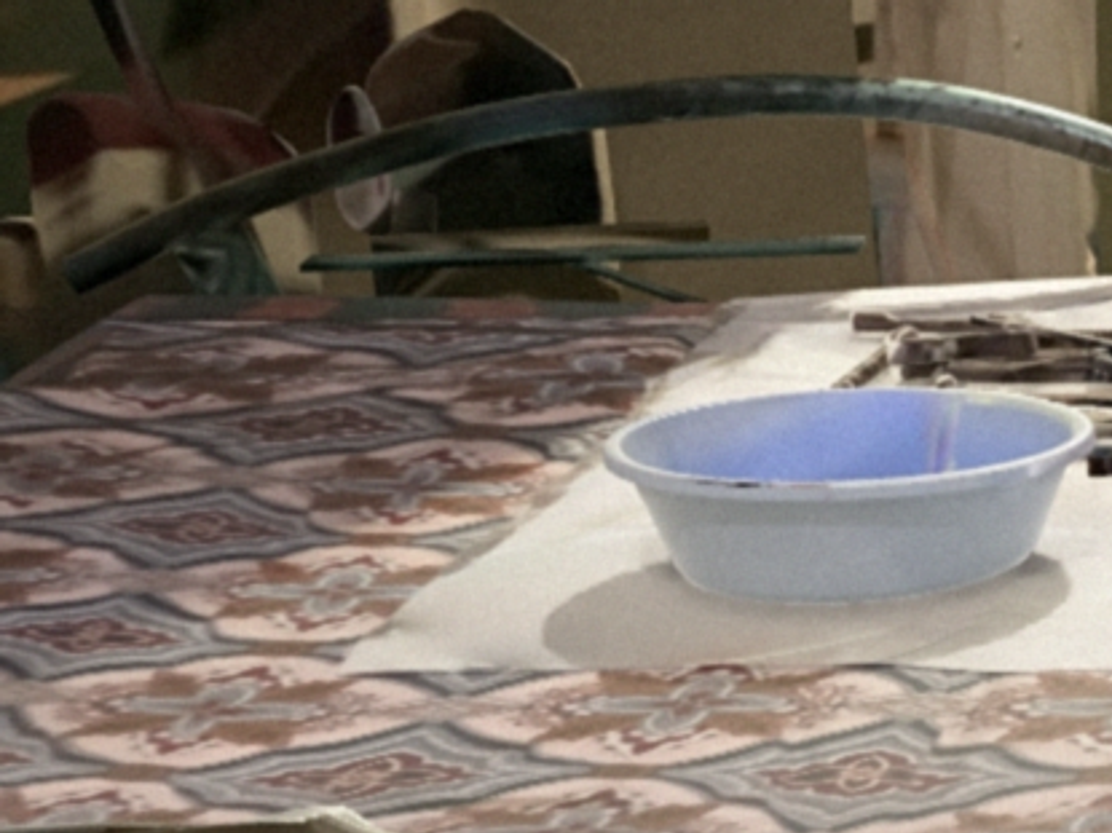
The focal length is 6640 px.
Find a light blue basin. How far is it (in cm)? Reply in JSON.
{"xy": [885, 528], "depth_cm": 419.9}
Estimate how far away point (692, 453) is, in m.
4.42
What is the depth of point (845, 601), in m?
4.23
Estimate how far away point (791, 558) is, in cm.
421.6
